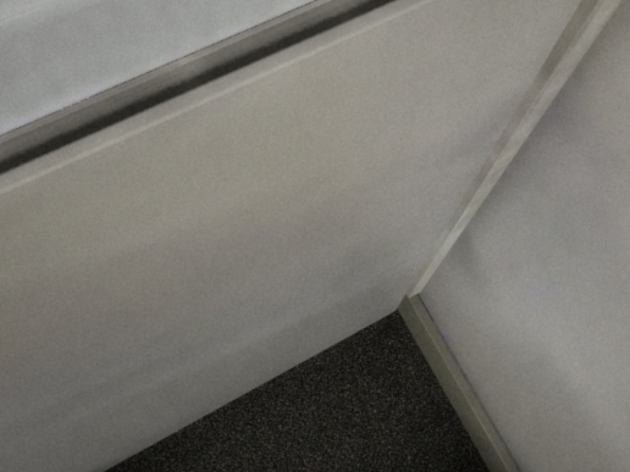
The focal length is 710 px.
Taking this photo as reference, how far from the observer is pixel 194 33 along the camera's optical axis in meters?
0.153

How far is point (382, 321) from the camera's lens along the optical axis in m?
1.014

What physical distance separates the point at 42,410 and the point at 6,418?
0.082ft

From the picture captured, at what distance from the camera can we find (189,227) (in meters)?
0.271

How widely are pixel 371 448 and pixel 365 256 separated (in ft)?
1.811

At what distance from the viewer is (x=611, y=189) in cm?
37.8

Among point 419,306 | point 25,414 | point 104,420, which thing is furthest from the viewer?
point 419,306

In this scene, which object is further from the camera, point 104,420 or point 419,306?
point 419,306

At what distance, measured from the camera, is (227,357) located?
1.886 ft

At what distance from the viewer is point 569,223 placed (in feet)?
1.451

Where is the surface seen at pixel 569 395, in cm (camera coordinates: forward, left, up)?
(58.9, -21.2, -13.3)

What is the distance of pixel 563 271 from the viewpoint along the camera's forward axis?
1.589ft

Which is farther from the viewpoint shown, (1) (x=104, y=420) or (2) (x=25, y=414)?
(1) (x=104, y=420)

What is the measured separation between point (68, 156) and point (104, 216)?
0.137 ft

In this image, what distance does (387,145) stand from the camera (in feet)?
0.977

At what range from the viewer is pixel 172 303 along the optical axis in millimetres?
353

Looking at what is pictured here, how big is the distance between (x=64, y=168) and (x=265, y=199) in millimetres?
106

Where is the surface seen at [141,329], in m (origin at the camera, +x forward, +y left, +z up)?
(0.368, 0.086, -0.046)

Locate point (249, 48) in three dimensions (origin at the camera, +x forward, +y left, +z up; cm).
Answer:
(20.5, 1.9, 5.4)

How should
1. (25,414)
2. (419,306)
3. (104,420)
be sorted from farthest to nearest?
1. (419,306)
2. (104,420)
3. (25,414)

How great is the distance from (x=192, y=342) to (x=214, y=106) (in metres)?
0.283

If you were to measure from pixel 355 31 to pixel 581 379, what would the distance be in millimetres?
436
